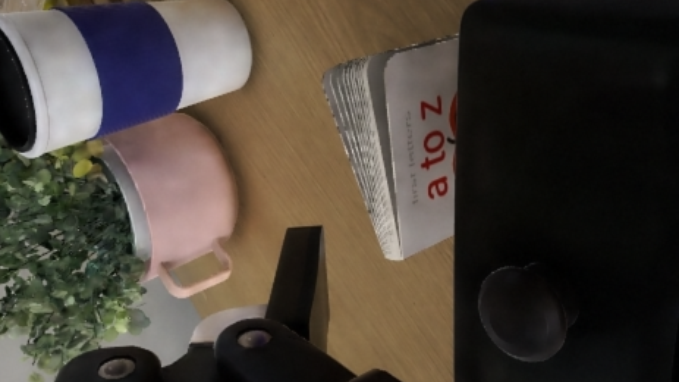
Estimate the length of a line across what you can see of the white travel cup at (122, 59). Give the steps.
Physical size ≈ 7.8 cm
Opposite edges: (105, 3), (142, 123)
Apparent size = √((142 − 105)² + (123 − 3)²) = 126 px
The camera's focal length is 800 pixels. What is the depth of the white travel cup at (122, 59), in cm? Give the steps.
Distance from the camera = focal length × physical size / apparent size = 800 × 7.8 / 126 = 49.5 cm
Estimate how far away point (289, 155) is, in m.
0.569
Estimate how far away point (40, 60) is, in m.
0.457
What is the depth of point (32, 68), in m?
0.453
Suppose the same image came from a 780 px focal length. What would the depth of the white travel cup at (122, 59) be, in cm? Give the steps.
Distance from the camera = focal length × physical size / apparent size = 780 × 7.8 / 126 = 48.3 cm
